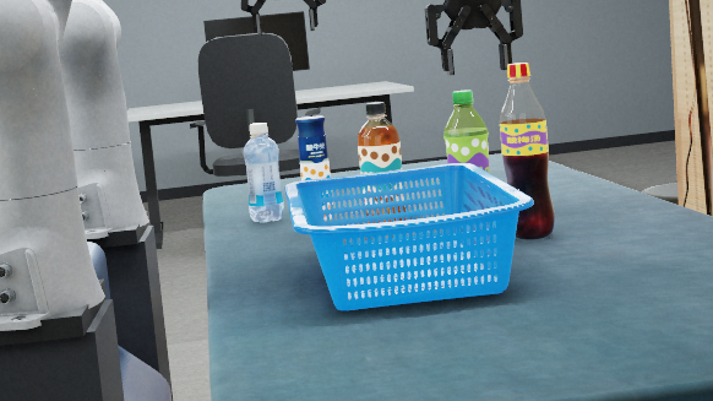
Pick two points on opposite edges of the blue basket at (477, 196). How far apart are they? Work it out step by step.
Physical size ≈ 22.5 cm
Edges: (313, 246), (516, 223)
Size in pixels = √((516 − 313)² + (246 − 223)²) = 204 px
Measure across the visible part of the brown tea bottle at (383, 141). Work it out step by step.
Physical size ≈ 6.3 cm
Edges: (357, 145), (399, 140)
Size in pixels = √((399 − 357)² + (145 − 140)²) = 42 px
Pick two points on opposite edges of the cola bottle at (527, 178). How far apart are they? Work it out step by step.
Physical size ≈ 22.2 cm
Edges: (518, 77), (533, 240)
Size in pixels = √((533 − 518)² + (240 − 77)²) = 164 px
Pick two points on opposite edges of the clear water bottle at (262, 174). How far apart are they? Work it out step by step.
Physical size ≈ 14.9 cm
Edges: (259, 133), (267, 221)
Size in pixels = √((267 − 259)² + (221 − 133)²) = 88 px
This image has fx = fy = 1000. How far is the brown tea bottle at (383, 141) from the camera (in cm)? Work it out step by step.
Depth = focal length × physical size / size in pixels = 1000 × 6.3 / 42 = 150.0 cm
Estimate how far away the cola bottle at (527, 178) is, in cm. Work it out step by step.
Depth = focal length × physical size / size in pixels = 1000 × 22.2 / 164 = 135.4 cm
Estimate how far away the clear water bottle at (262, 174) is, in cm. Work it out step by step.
Depth = focal length × physical size / size in pixels = 1000 × 14.9 / 88 = 169.3 cm
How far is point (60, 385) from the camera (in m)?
1.144
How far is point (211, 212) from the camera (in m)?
1.837
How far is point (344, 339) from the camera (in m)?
1.018
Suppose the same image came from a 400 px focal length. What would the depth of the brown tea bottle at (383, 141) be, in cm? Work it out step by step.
Depth = focal length × physical size / size in pixels = 400 × 6.3 / 42 = 60.0 cm
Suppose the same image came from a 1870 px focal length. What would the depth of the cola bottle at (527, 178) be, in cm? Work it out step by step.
Depth = focal length × physical size / size in pixels = 1870 × 22.2 / 164 = 253.1 cm
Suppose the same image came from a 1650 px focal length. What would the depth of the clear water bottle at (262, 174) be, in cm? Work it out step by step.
Depth = focal length × physical size / size in pixels = 1650 × 14.9 / 88 = 279.4 cm
